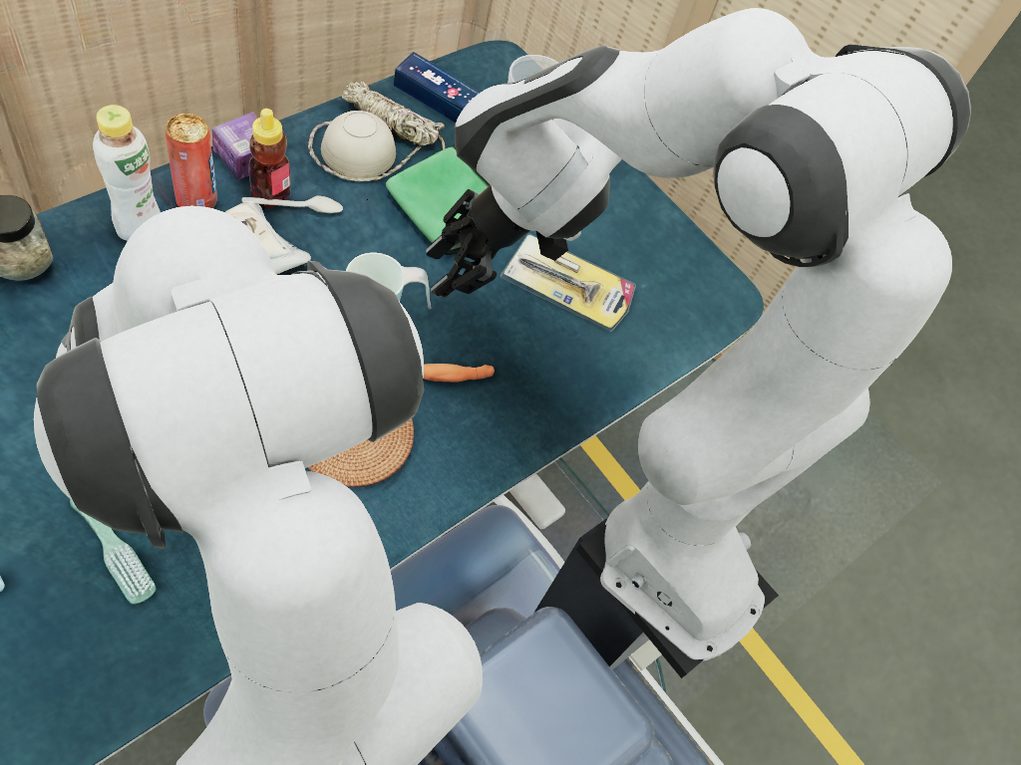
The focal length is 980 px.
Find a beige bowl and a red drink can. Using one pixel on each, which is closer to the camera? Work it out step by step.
Beige bowl: at (358, 136), depth: about 147.6 cm
Red drink can: at (189, 139), depth: about 130.3 cm
Comparison: 130.3 < 147.6
Closer to the camera: red drink can
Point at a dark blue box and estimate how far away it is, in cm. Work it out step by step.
Location: (406, 78)
Edges: (423, 103), (444, 69)
Span in pixels = sqrt((444 - 423)^2 + (103 - 69)^2) = 40 px
Real span: about 6.5 cm
Depth = focal length * real span / span in pixels = 980 * 6.5 / 40 = 159.2 cm
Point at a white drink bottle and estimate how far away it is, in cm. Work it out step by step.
Location: (131, 164)
Edges: (105, 186), (150, 174)
Span in pixels = sqrt((150 - 105)^2 + (186 - 174)^2) = 47 px
Real span: about 6.1 cm
Depth = focal length * real span / span in pixels = 980 * 6.1 / 47 = 127.2 cm
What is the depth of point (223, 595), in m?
0.534
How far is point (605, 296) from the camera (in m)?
1.469
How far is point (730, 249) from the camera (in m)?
2.163
